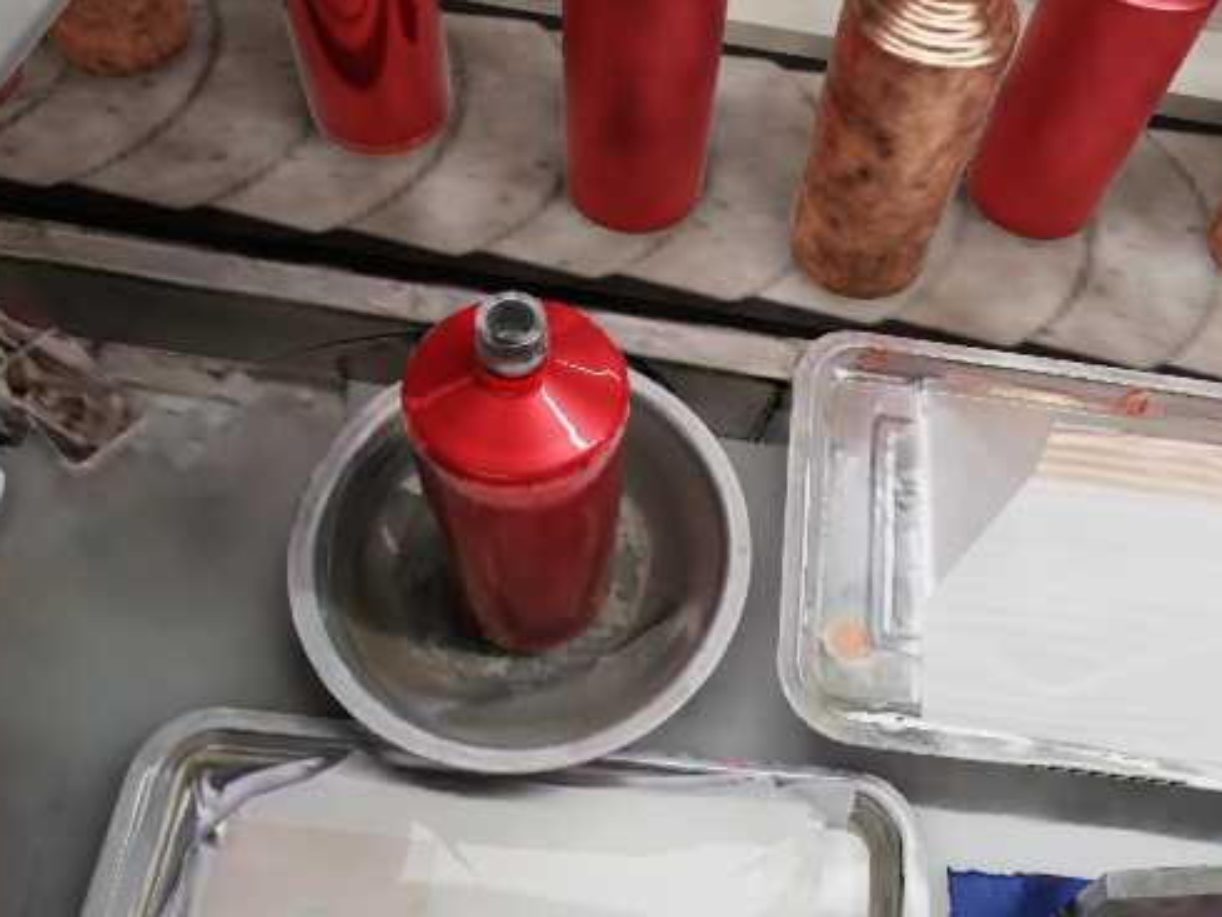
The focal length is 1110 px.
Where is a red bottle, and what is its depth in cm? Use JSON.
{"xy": [361, 18], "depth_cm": 55.7}
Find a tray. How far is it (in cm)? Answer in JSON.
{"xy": [860, 403], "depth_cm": 56.8}
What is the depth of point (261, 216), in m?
0.609
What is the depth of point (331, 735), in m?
0.489
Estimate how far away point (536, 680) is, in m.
0.526
